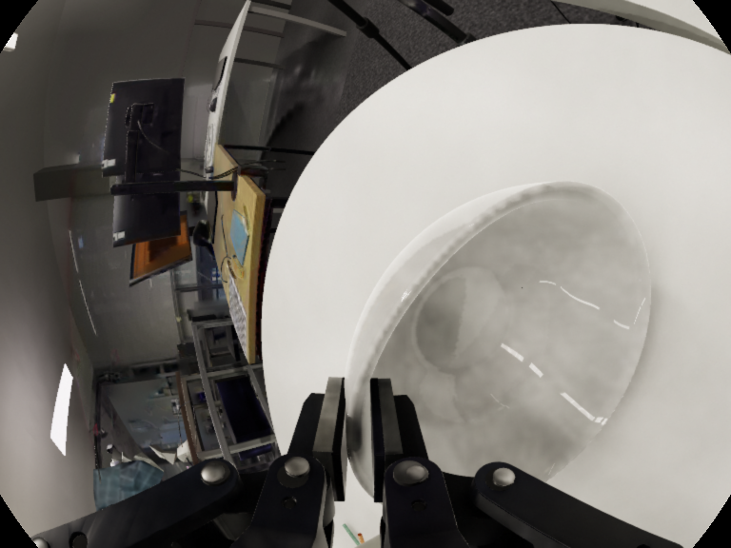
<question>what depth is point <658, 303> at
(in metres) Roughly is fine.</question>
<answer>0.10 m</answer>
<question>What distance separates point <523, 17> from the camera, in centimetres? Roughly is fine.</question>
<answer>67 cm</answer>
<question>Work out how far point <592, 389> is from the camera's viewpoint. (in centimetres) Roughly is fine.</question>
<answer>12 cm</answer>
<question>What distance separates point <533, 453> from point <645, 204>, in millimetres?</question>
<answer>152 mm</answer>
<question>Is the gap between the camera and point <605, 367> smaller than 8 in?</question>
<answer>yep</answer>
